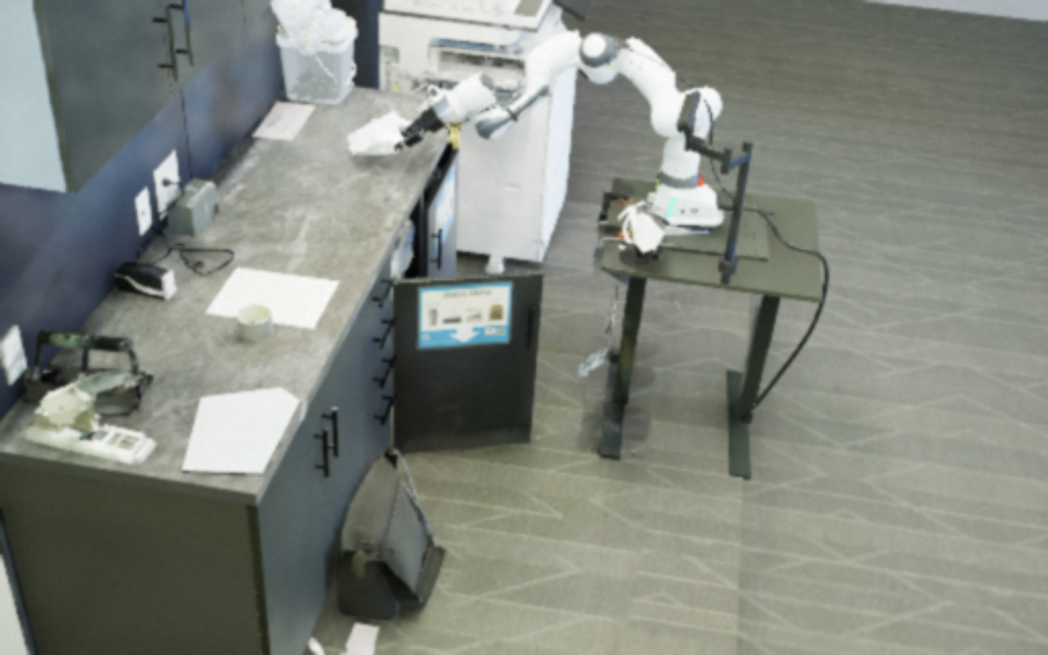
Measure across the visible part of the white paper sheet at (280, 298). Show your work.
Real size ≈ 28.6 cm
Opposite edges: (219, 290), (326, 304)
Size in pixels = √((326 − 219)² + (304 − 290)²) = 108 px
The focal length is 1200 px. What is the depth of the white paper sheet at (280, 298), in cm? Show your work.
Distance from the camera = focal length × real size / size in pixels = 1200 × 28.6 / 108 = 317.8 cm
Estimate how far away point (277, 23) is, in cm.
403.4
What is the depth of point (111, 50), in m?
2.258
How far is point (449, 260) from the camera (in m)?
4.415
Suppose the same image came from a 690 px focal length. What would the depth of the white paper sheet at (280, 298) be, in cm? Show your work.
Distance from the camera = focal length × real size / size in pixels = 690 × 28.6 / 108 = 182.7 cm
